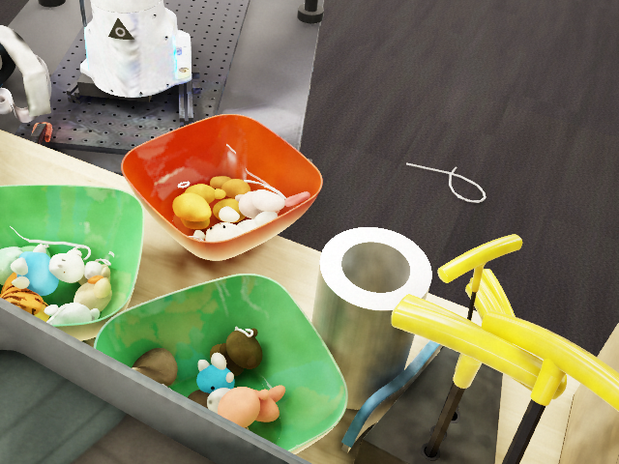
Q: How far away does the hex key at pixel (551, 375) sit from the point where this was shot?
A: Around 47.7cm
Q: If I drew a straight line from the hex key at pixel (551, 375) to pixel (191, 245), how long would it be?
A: Around 40.3cm
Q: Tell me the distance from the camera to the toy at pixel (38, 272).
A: Around 72.2cm
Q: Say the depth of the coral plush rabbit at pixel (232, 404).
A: Around 62.7cm
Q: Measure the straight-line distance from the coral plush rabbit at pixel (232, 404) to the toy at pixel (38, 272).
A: Around 25.7cm
